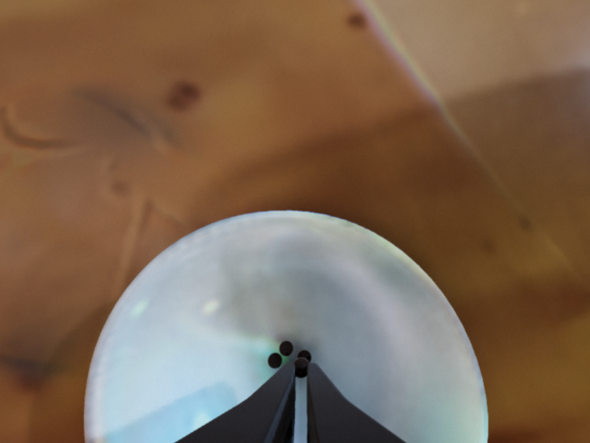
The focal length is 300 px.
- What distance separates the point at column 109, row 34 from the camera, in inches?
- 6.0 inches
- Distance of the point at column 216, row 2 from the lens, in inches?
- 5.7 inches
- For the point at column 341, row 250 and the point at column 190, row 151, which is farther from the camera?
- the point at column 190, row 151
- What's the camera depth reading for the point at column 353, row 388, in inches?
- 4.5 inches
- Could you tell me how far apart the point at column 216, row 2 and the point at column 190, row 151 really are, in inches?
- 3.0 inches
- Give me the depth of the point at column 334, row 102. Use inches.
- 5.3 inches
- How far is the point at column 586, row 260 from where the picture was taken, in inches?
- 4.6 inches
